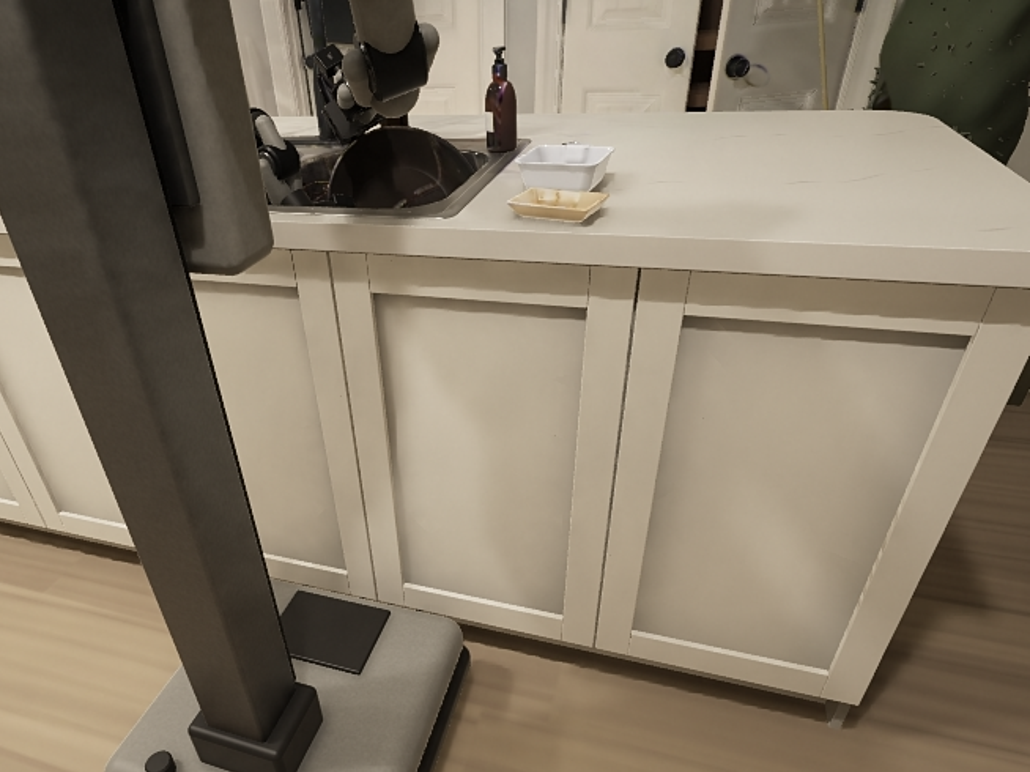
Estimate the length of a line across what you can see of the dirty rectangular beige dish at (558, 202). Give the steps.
Real span: about 11.9 cm
Edges: (507, 200), (598, 208)
Span in pixels = sqrt((598 - 507)^2 + (208 - 200)^2) = 91 px
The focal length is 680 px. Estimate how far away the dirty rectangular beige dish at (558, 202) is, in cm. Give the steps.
Distance = focal length * real span / span in pixels = 680 * 11.9 / 91 = 88.9 cm
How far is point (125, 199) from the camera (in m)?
0.592
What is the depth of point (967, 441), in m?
0.863
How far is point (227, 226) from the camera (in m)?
0.686
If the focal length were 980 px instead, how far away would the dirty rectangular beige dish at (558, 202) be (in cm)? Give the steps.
Distance = focal length * real span / span in pixels = 980 * 11.9 / 91 = 128.2 cm
